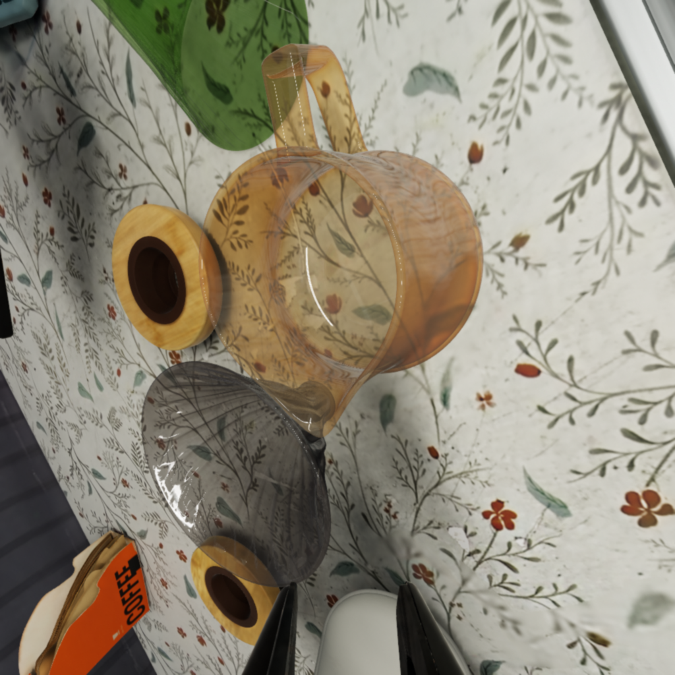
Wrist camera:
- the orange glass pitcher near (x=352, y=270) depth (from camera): 17.7cm
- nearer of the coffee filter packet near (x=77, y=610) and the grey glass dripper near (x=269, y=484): the grey glass dripper
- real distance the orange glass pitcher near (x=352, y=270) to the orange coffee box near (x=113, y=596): 48.9cm
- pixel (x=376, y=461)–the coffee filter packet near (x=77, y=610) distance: 40.5cm
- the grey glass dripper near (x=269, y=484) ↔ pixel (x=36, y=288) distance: 37.8cm
